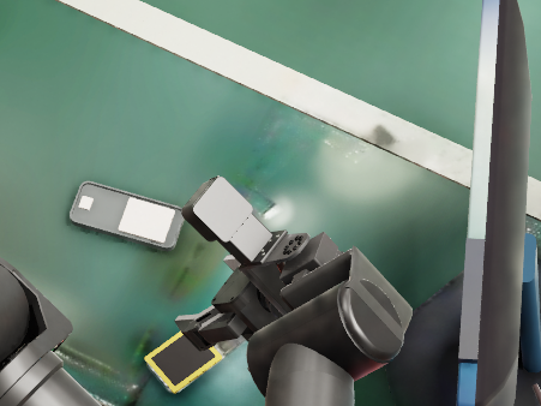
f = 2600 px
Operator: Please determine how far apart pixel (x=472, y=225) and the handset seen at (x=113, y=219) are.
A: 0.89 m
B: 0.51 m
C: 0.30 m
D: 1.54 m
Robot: B
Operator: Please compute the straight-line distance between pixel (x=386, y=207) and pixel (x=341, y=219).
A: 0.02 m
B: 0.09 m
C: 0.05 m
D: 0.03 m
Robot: C
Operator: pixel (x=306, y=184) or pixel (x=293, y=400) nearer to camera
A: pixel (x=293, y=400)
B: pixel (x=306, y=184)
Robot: A
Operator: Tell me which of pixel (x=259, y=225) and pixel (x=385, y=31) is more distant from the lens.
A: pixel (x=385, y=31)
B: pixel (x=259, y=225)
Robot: A
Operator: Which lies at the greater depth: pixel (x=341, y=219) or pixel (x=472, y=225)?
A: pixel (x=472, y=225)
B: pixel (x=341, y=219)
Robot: B
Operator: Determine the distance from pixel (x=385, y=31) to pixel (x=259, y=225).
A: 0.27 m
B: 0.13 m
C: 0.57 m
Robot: C
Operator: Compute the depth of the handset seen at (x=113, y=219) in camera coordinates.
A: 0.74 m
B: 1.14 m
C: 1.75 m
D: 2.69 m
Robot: D
